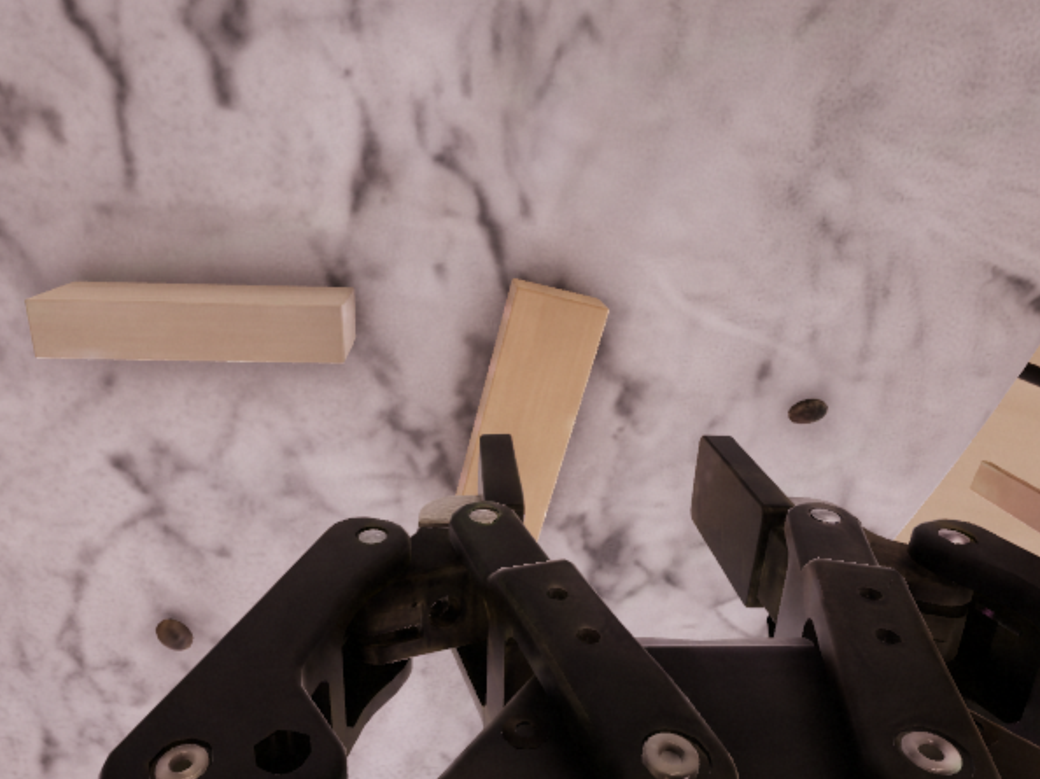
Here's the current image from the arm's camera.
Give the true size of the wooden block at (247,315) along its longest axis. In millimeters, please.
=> 78 millimeters.
